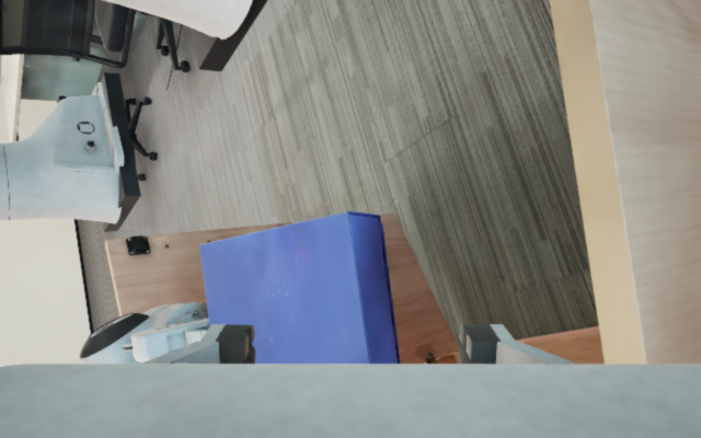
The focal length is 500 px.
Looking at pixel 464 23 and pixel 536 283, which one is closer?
pixel 536 283

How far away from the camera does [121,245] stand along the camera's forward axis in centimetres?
104.1

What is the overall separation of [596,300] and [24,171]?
2.385 ft

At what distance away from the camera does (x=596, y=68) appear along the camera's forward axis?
0.708 feet

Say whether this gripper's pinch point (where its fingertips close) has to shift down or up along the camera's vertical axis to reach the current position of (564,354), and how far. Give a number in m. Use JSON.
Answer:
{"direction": "down", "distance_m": 0.253}

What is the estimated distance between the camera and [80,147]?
722 mm

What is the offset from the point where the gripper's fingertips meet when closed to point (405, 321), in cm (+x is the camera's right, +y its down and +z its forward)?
(14.4, 22.7, 113.5)

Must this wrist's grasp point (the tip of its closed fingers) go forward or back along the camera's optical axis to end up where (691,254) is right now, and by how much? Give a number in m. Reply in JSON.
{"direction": "forward", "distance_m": 0.071}

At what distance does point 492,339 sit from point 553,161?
3.599 feet

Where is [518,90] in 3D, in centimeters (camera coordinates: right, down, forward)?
(41.2, -31.5, 121.5)

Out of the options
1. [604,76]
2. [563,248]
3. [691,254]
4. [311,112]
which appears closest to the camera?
[604,76]

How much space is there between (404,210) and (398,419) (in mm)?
1472

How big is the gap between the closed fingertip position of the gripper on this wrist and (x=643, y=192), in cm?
15.0

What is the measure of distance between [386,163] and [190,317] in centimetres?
99.8

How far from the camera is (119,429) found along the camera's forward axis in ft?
0.329

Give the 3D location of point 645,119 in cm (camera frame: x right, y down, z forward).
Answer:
(14.1, -4.7, 23.7)

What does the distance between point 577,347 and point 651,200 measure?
952mm

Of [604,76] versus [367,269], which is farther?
[367,269]

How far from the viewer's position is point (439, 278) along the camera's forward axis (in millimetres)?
1469

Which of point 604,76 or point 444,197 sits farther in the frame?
point 444,197

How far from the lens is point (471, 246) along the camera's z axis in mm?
1367

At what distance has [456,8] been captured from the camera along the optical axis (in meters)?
1.346

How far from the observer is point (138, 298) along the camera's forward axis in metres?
1.001

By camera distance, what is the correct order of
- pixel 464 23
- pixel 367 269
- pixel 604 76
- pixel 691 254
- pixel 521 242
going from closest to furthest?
pixel 604 76
pixel 691 254
pixel 367 269
pixel 521 242
pixel 464 23

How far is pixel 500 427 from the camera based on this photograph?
101mm

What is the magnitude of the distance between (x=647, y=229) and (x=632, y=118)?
0.051m

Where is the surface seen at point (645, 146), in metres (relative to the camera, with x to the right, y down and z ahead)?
(0.139, -0.034, 0.234)
